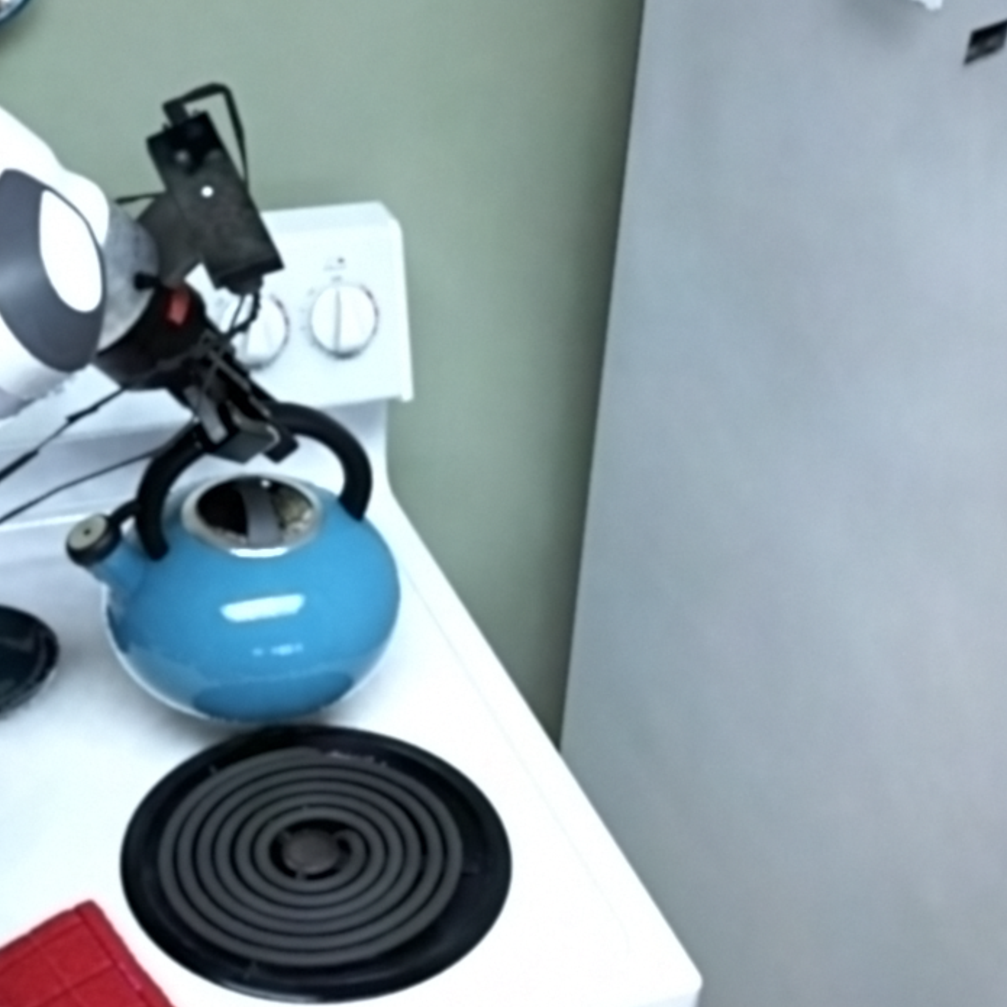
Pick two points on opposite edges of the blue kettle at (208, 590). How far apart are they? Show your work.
Physical size ≈ 19.1 cm
Edge pixels: (111, 640), (369, 510)
Size in the image = √((369 - 111)² + (640 - 510)²) = 289 px
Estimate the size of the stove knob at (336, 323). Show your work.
Physical size ≈ 5.1 cm
Edge pixels: (319, 341), (364, 296)
Size in the image = √((364 - 319)² + (341 - 296)²) = 64 px
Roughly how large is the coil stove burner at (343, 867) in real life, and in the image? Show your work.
Physical size ≈ 18.8 cm
Edge pixels: (166, 828), (451, 892)
Size in the image = √((451 - 166)² + (892 - 828)²) = 292 px
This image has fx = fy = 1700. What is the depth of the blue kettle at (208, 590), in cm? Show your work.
Depth = focal length · physical size / size in the image = 1700 · 19.1 / 289 = 112.4 cm
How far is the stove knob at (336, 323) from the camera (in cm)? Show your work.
Depth = focal length · physical size / size in the image = 1700 · 5.1 / 64 = 135.5 cm
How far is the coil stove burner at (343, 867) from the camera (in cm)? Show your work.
Depth = focal length · physical size / size in the image = 1700 · 18.8 / 292 = 109.5 cm
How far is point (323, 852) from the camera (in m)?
1.070
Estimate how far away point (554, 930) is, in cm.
103.6
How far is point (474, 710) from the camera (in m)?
1.216
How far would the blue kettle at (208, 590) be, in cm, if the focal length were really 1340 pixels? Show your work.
Depth = focal length · physical size / size in the image = 1340 · 19.1 / 289 = 88.6 cm
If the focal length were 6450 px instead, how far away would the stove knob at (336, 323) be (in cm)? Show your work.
Depth = focal length · physical size / size in the image = 6450 · 5.1 / 64 = 514.0 cm
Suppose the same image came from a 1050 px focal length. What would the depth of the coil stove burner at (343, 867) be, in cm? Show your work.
Depth = focal length · physical size / size in the image = 1050 · 18.8 / 292 = 67.6 cm
